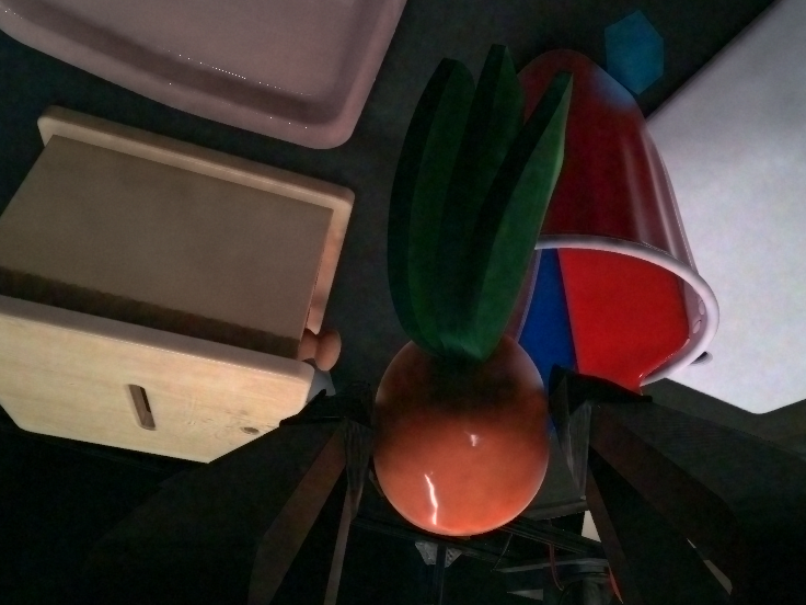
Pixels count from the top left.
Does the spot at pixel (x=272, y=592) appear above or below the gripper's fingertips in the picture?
The spot at pixel (x=272, y=592) appears below the gripper's fingertips in the picture.
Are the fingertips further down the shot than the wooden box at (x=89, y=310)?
Yes.
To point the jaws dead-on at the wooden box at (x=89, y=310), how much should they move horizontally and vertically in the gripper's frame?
It's 146 mm left and 34 mm down.
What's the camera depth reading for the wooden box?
Depth: 252 mm.
